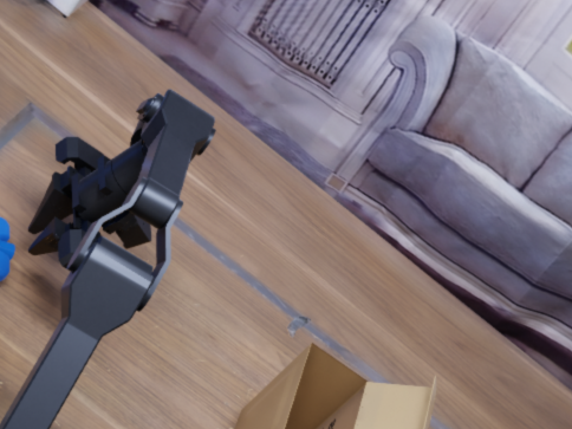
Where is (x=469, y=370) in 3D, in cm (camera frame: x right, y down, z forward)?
(26.2, 22.3, 224.3)

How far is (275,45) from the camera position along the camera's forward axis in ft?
7.27

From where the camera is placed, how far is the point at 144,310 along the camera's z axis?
1.96 m

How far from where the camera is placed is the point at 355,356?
212.2 cm

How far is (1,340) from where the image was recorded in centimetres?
179.8

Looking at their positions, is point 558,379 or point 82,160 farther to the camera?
point 558,379

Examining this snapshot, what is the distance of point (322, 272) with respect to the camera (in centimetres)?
219.5

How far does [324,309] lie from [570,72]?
0.46 metres

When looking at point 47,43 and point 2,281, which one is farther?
point 47,43

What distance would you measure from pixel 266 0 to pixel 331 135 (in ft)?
0.72

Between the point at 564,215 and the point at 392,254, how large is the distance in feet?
0.90

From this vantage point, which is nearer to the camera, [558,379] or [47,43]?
[47,43]

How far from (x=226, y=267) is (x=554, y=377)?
1.883ft

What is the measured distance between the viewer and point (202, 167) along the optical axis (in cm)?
219.3

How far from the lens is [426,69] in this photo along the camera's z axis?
2.16 meters

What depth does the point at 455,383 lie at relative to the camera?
7.239 feet

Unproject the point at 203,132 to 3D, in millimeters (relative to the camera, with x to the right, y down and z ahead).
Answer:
(-89, -89, 1722)
